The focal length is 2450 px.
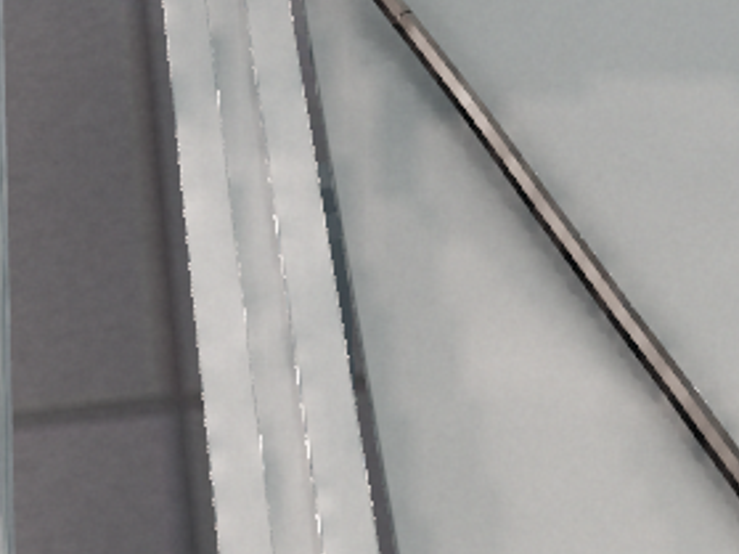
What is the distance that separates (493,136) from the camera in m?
0.570

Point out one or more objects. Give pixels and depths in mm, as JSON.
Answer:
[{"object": "cable", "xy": [499, 141], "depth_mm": 568}]

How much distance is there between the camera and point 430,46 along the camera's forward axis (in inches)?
23.30

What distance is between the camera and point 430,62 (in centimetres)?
58.9

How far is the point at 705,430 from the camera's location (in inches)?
19.90
